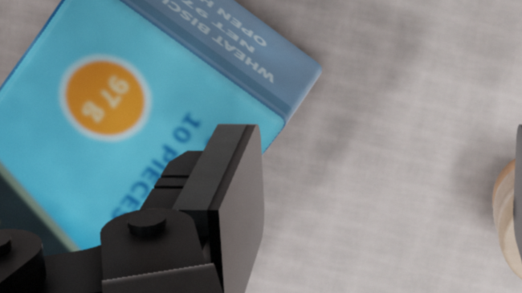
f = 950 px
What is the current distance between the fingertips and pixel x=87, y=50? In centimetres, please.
6.8 centimeters.

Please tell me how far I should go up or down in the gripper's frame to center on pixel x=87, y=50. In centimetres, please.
Up by 1.6 centimeters.

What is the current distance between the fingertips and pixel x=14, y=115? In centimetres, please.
8.1 centimeters.

